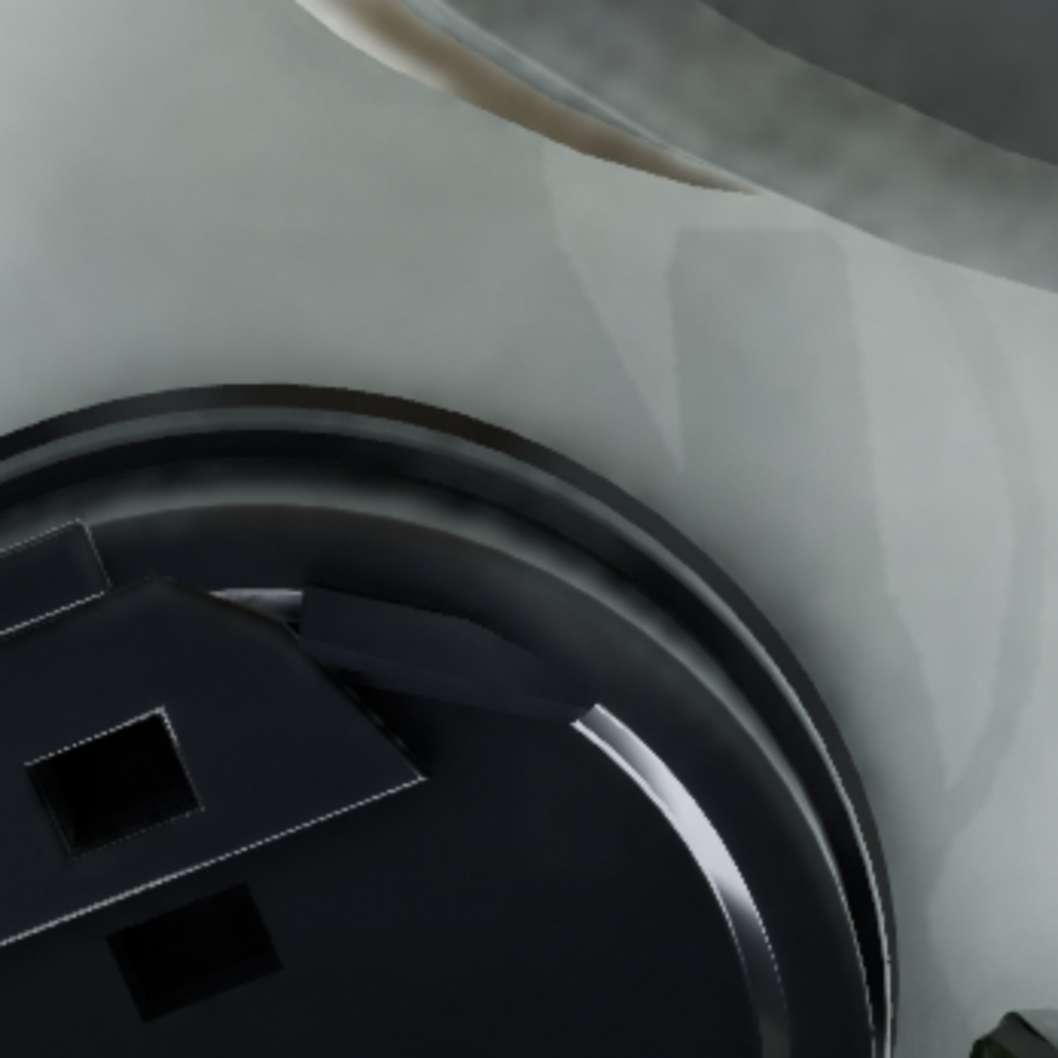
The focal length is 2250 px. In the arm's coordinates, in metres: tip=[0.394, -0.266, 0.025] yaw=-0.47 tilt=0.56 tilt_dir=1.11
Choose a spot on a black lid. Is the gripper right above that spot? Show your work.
Black lid: at (346, 952)
Going straight down, the gripper lands at: (283, 946)
Gap right in the image: about 0.004 m
Gap up in the image: about 0.000 m
Image right, in the arm's axes = (cos(yaw), sin(yaw)) = (cos(-0.47), sin(-0.47)) = (0.892, -0.453)
Image up, in the arm's axes = (-sin(yaw), cos(yaw)) = (0.453, 0.892)
Move = gap right * image right + gap up * image up = 0.004 * (0.892, -0.453) + 0.000 * (0.453, 0.892) = (0.004, -0.002) m
New position = tip + move = (0.394, -0.266) + (0.004, -0.002) = (0.398, -0.268) m
Length of the move = sqrt(0.004^2 + (-0.002)^2) = 0.004 m
Lined up (within 0.02 m)? 0.004 < 0.02, so yes
